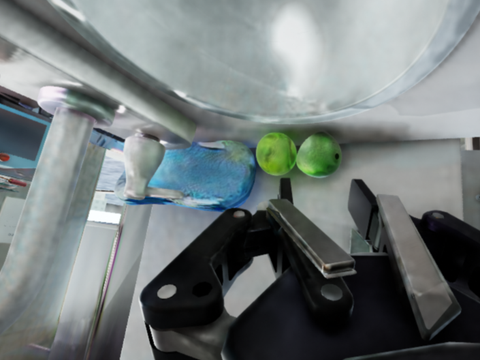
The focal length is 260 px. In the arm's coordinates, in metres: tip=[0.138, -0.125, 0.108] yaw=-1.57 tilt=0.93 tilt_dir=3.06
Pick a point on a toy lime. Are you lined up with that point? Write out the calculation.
Toy lime: at (283, 158)
Where the gripper would land if it went straight down: (325, 121)
Offset right in the image: about -0.026 m
Offset up in the image: about -0.019 m
Image right, in the arm's axes = (cos(yaw), sin(yaw)) = (cos(-1.57), sin(-1.57)) = (0.001, -1.000)
Image up, in the arm's axes = (-sin(yaw), cos(yaw)) = (1.000, 0.001)
Move = offset right * image right + offset up * image up = -0.026 * (0.001, -1.000) + (-0.019) * (1.000, 0.001) = (-0.019, 0.026) m
Goal = tip + move = (0.138, -0.125) + (-0.019, 0.026) = (0.119, -0.099) m
Distance to move = sqrt((-0.019)^2 + 0.026^2) = 0.032 m
Lined up (within 0.02 m)? 0.032 >= 0.02, so no
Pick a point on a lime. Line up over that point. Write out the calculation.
Lime: at (323, 160)
Where the gripper would land if it went straight down: (325, 121)
Offset right in the image: about 0.002 m
Offset up in the image: about -0.009 m
Image right, in the arm's axes = (cos(yaw), sin(yaw)) = (cos(-1.57), sin(-1.57)) = (0.001, -1.000)
Image up, in the arm's axes = (-sin(yaw), cos(yaw)) = (1.000, 0.001)
Move = offset right * image right + offset up * image up = 0.002 * (0.001, -1.000) + (-0.009) * (1.000, 0.001) = (-0.009, -0.002) m
Goal = tip + move = (0.138, -0.125) + (-0.009, -0.002) = (0.129, -0.127) m
Distance to move = sqrt((-0.009)^2 + (-0.002)^2) = 0.009 m
Lined up before moving (within 0.02 m)? 0.009 < 0.02, so yes
